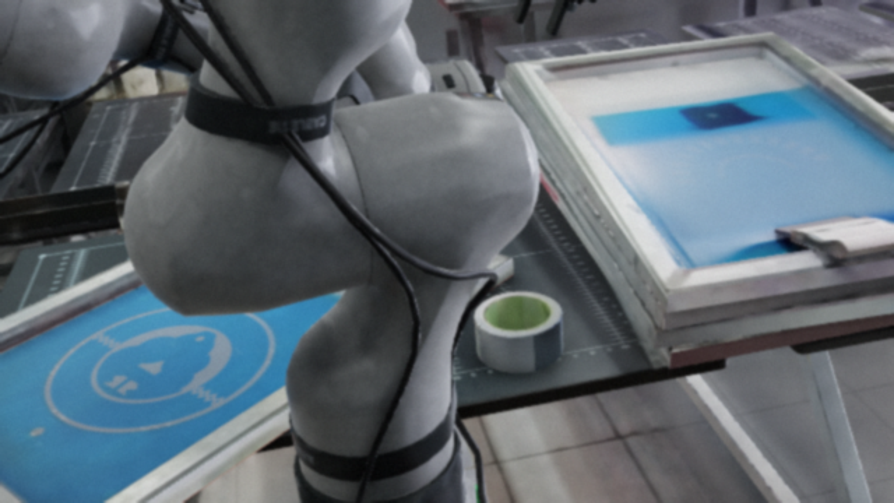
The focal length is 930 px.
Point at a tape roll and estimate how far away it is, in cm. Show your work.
Pixel: (538, 323)
Edges: (474, 332), (562, 332)
Span in pixels = 562 − 474 = 88 px
Physical span ≈ 9.9 cm
Distance = focal length × physical span / span in pixels = 930 × 9.9 / 88 = 104.6 cm
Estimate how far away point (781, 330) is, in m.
1.024
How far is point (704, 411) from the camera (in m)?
2.165
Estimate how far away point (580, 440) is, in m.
2.195
